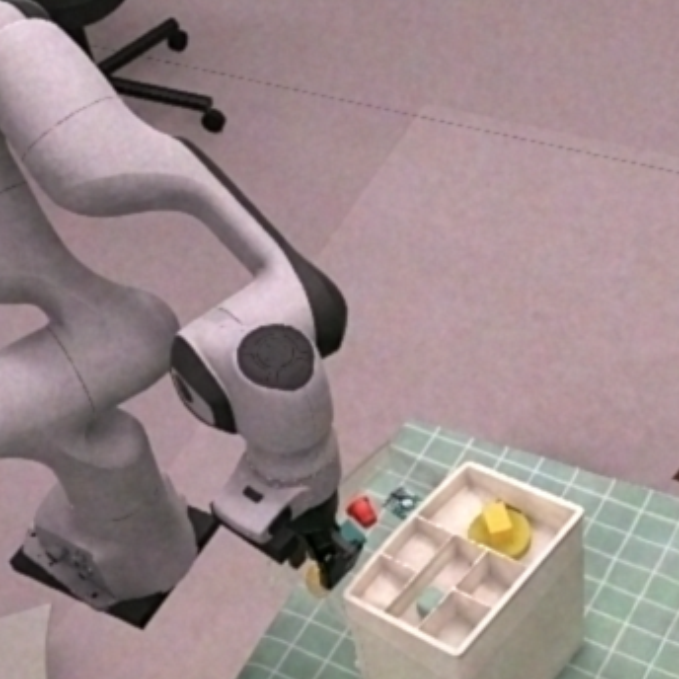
sensor-to-white compartment box at (528, 614) distance: 1.45 metres
additional distance the surface at (44, 0) beyond the surface at (285, 304): 1.77 metres
camera-to-surface at (271, 549) distance: 1.36 metres
the white compartment box at (528, 614) ↔ the surface at (93, 316) distance: 0.54 metres
measured distance the surface at (44, 0) to the surface at (271, 549): 2.08 metres
